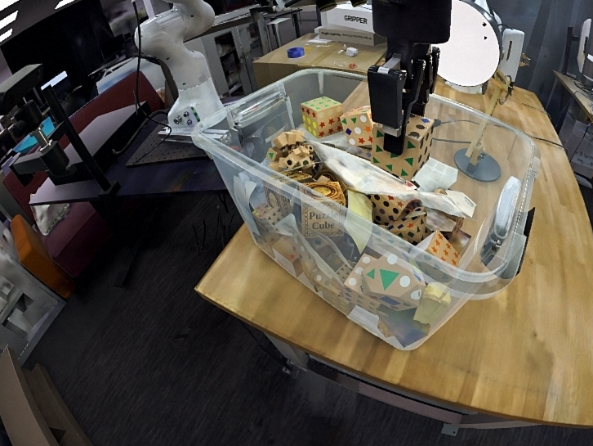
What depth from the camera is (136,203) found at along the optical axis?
1599mm

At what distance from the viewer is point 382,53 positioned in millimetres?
1337

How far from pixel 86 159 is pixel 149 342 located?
0.994m

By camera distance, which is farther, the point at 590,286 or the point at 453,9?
the point at 590,286

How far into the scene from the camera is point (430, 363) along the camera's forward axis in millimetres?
373

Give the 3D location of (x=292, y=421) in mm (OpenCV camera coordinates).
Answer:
(-21, 798, 905)

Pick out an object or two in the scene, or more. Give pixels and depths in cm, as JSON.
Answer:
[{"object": "crumpled plastic bag", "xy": [331, 156], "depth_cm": 42.4}, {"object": "wooden block", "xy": [321, 125], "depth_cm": 46.6}]

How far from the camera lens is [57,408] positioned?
860 mm

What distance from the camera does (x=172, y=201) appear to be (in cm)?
189.4

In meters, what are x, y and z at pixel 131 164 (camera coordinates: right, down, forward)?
(-0.580, -0.206, 0.833)

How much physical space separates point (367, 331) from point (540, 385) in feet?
1.169

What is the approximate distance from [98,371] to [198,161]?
4.348 ft

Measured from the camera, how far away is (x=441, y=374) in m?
0.357

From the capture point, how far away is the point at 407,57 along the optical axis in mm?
192

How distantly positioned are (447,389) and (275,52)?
1943 millimetres

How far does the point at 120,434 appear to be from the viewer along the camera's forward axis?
0.864m

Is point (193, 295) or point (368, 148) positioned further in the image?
point (193, 295)

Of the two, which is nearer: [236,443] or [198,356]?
[236,443]
